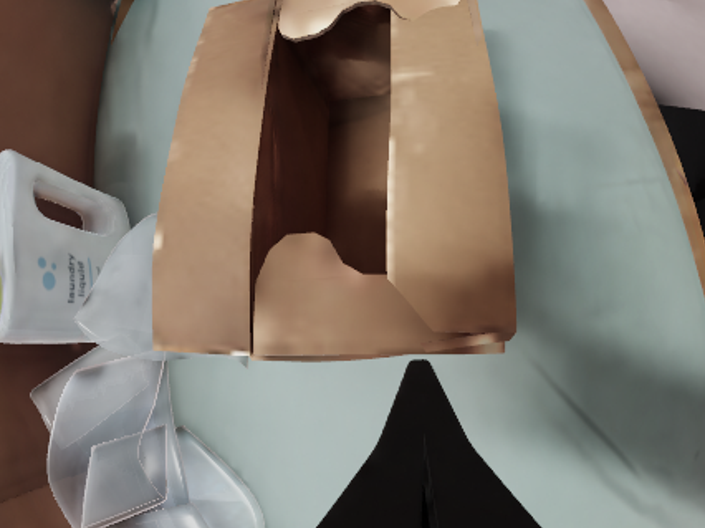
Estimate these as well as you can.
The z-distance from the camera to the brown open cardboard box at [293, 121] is 22.7 cm.
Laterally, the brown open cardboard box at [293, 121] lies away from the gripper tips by 7.4 cm left.
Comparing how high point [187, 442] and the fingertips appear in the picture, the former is lower.
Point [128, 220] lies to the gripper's left.
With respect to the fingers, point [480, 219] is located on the right.
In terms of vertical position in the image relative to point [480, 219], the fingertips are further down.
